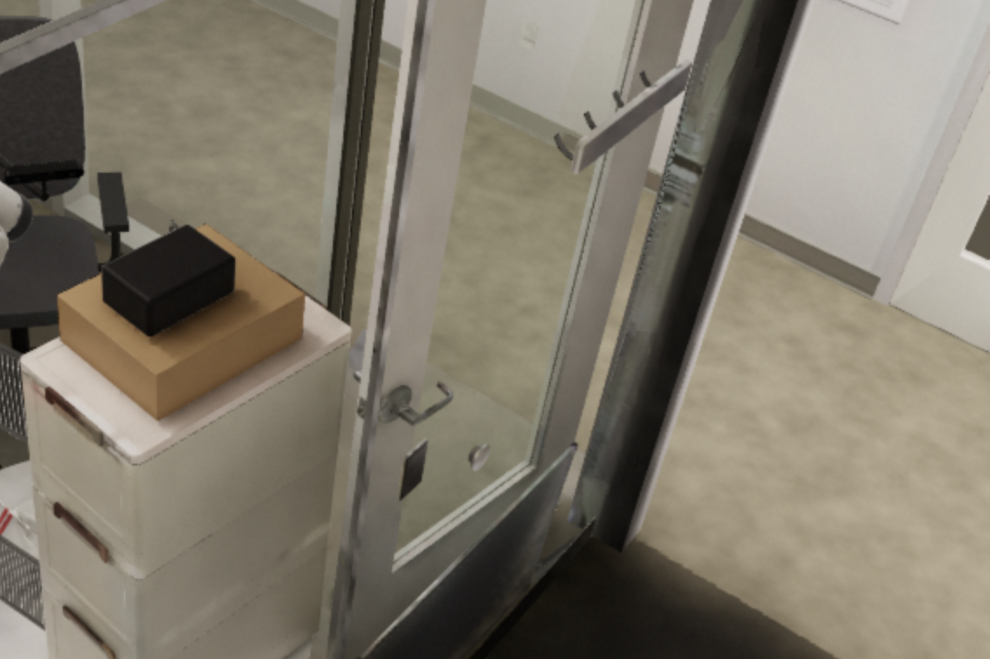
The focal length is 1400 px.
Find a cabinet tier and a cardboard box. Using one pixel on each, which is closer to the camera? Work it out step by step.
Cabinet tier: at (236, 558), depth ~ 248.4 cm
Cardboard box: at (178, 372), depth ~ 214.3 cm
Comparison: 214.3 < 248.4
Closer to the camera: cardboard box
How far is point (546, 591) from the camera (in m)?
4.014
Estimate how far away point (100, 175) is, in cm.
410.0
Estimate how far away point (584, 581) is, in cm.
406.0
